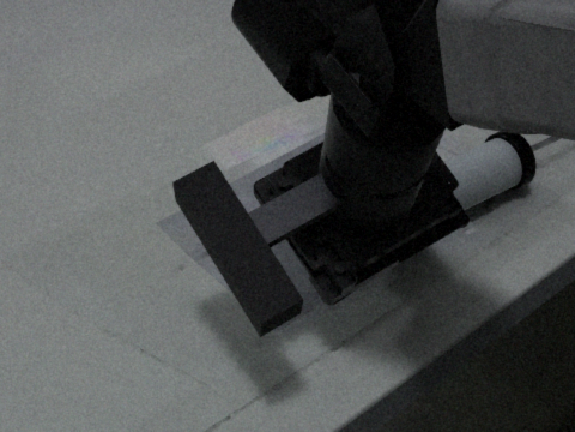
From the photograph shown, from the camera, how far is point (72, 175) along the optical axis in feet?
2.460

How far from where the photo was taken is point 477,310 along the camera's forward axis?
1.974 feet

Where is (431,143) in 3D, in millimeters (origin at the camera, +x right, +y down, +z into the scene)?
(67, -34, 439)

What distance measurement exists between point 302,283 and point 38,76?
0.383m

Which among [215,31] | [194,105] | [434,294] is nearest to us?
[434,294]

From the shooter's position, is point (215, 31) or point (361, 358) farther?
point (215, 31)

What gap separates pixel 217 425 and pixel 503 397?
1.032m

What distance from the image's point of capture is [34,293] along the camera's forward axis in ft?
2.118

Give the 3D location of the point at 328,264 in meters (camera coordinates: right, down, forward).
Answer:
(0.023, 0.027, 0.529)

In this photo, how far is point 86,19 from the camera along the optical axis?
0.960 metres

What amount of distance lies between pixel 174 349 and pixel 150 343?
0.017 m

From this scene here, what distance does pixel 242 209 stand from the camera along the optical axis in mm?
499

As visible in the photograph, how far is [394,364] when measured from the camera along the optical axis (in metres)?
0.572

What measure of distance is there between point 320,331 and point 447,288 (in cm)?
9.1

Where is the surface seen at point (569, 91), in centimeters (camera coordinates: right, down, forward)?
(9.8, -4.3, 32.8)

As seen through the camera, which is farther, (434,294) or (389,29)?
(434,294)

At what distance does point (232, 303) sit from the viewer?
0.621 meters

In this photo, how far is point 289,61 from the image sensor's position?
46.1 cm

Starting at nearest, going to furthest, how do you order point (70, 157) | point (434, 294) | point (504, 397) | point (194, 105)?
point (434, 294)
point (70, 157)
point (194, 105)
point (504, 397)

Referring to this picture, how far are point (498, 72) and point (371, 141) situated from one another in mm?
101

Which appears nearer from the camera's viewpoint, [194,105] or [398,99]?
[398,99]

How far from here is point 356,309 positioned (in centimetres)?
60.8

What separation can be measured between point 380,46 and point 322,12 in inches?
2.57
